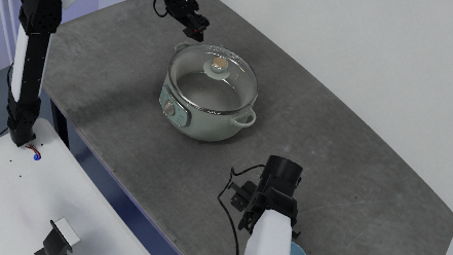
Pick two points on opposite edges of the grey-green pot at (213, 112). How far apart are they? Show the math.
Physical size ~ 24.7 cm
Endpoints: (159, 99), (253, 123)
Size in pixels = sqrt((253 - 159)**2 + (123 - 99)**2) = 97 px
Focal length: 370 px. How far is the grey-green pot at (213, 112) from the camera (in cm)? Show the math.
Depth = focal length * physical size / size in pixels = 370 * 24.7 / 97 = 94.2 cm
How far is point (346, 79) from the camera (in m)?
1.137
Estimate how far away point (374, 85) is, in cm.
106.3
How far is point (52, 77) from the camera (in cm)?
102.1
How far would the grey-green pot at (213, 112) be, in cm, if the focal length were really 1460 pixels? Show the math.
Depth = focal length * physical size / size in pixels = 1460 * 24.7 / 97 = 371.8 cm
